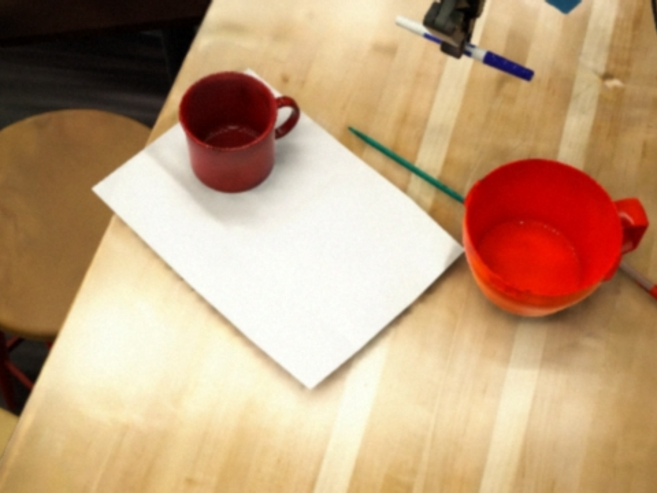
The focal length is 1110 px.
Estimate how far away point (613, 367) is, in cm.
98.0
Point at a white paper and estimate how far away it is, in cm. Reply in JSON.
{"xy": [310, 277], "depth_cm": 101.0}
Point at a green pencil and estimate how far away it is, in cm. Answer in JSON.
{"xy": [416, 171], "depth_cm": 106.6}
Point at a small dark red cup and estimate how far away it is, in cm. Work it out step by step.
Pixel: (229, 143)
Edge pixels: (201, 183), (256, 78)
Apparent size = √((256 − 201)² + (183 − 78)²) = 119 px
Physical size ≈ 11.2 cm
Distance = focal length × physical size ÷ apparent size = 1110 × 11.2 ÷ 119 = 104.5 cm
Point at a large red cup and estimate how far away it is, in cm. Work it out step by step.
Pixel: (575, 236)
Edge pixels: (464, 201), (613, 275)
Apparent size = √((613 − 464)² + (275 − 201)²) = 166 px
Physical size ≈ 14.1 cm
Distance = focal length × physical size ÷ apparent size = 1110 × 14.1 ÷ 166 = 94.3 cm
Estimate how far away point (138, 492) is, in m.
0.911
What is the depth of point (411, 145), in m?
1.087
